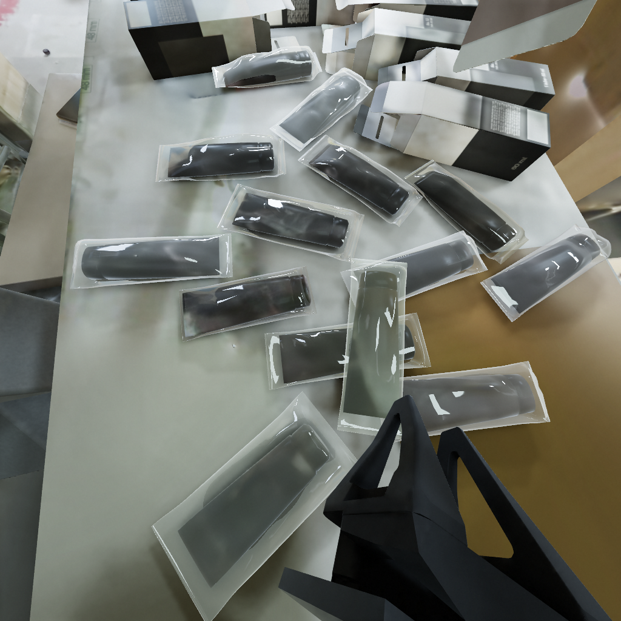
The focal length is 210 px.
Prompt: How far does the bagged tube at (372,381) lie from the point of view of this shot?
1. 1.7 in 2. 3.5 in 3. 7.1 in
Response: 3

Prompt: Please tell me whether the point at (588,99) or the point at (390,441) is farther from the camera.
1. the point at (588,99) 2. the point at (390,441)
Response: 1

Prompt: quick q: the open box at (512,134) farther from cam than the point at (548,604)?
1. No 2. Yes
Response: 2

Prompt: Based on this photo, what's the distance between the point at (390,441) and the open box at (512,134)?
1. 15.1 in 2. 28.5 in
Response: 1

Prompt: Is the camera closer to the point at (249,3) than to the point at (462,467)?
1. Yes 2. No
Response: 2

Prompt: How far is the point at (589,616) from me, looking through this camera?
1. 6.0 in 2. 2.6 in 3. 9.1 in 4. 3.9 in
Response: 2

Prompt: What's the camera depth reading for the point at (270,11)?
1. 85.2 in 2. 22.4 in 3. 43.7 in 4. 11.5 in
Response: 4

